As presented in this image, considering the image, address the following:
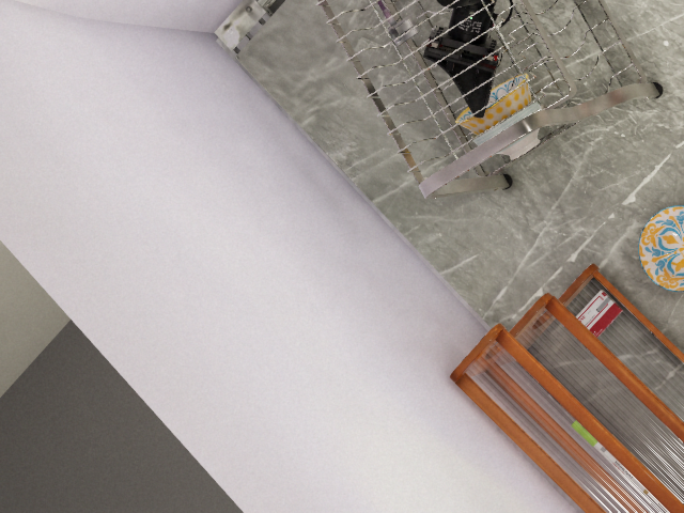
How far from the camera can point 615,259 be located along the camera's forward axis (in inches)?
150.86

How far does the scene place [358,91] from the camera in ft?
12.999

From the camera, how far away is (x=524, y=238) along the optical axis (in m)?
3.880

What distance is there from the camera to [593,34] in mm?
3775

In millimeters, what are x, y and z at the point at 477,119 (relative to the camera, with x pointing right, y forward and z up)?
(191, 3742, 194)

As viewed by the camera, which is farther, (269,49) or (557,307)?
(269,49)

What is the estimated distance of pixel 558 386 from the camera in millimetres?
3564

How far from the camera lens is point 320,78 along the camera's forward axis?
3983mm

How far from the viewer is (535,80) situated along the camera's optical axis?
12.666 ft

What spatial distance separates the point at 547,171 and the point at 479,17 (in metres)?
0.297

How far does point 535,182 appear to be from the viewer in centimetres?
386.9

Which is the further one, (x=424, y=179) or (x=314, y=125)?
(x=314, y=125)

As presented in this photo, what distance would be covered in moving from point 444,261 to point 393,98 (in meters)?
0.254

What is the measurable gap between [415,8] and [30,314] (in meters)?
1.208

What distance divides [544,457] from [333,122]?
2.238 ft

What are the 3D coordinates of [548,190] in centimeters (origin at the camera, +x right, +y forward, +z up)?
(30.2, 386.3, 9.6)
